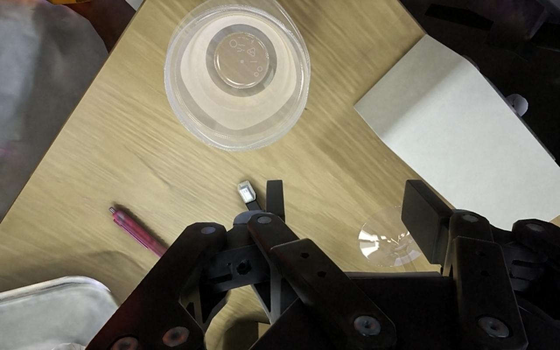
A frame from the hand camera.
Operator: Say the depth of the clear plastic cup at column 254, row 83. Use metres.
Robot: 0.286
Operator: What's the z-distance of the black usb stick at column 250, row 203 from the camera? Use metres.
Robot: 0.329
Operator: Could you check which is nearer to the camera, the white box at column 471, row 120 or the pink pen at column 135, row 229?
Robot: white box
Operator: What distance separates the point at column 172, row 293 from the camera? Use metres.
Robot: 0.088
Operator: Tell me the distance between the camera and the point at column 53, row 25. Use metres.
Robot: 0.369
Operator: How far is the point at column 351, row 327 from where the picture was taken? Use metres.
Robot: 0.072
